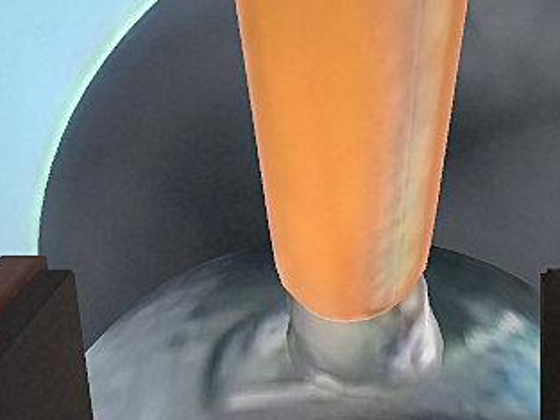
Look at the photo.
Query: Which is nearest the camera out of the point at (110, 419) and the point at (478, 177)?
Result: It looks like the point at (110, 419) is nearer.
Query: Could you estimate how far the point at (516, 77) is from the camera?
Result: I'd say 0.174 metres.
Query: Which is closer to the camera if you compare the point at (297, 345) and the point at (365, 0)?
Result: Looks like the point at (365, 0).
Query: Depth reading at the point at (482, 108)?
Result: Its depth is about 0.179 metres.
Query: Does the gap between the lens and the point at (167, 213) exceed 0.1 metres? Return a boolean.
Result: true
